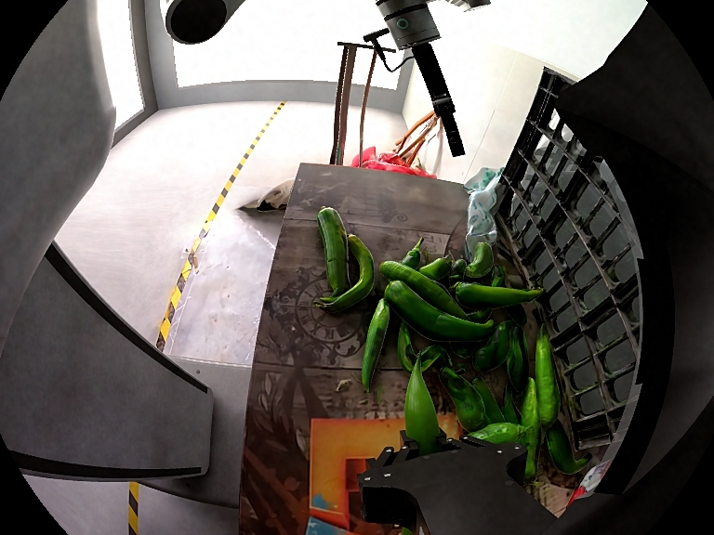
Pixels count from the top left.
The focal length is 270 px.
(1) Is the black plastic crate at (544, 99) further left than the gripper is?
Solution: Nope
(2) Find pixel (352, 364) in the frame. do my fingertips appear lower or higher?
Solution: In the frame, the fingertips appear lower than pixel (352, 364).
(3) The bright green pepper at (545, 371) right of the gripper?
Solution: Yep
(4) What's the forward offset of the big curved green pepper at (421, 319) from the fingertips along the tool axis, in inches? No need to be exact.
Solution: Along the tool axis, the big curved green pepper at (421, 319) sits beyond the tool tip by 3 inches.
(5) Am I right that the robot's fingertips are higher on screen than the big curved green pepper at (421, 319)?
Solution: Nope.
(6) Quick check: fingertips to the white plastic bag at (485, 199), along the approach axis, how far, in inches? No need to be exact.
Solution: The along-axis distance from the fingertips to the white plastic bag at (485, 199) works out to 7 inches.
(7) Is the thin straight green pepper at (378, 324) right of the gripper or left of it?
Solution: Relative to my fingers, the thin straight green pepper at (378, 324) is on my left.
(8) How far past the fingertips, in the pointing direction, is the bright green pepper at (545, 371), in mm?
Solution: Measured along the approach axis, the fingertips are short of the bright green pepper at (545, 371) by 63 millimetres.
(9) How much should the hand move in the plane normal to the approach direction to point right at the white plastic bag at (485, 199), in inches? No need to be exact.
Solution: Aligning the claw with the white plastic bag at (485, 199) in the end effector's frame takes 7 inches to the right and 11 inches up.
